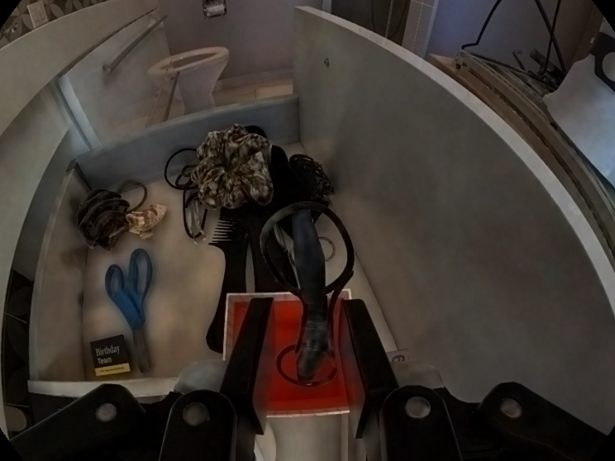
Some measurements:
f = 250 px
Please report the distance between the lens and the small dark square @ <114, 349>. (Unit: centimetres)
17.7 cm

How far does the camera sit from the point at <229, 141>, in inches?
9.5 in

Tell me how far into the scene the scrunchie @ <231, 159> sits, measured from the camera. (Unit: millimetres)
252 mm

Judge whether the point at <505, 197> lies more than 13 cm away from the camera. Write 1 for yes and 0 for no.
0

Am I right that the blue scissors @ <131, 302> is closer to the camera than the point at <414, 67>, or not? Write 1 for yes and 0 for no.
0

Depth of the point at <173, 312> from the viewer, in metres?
0.214 m

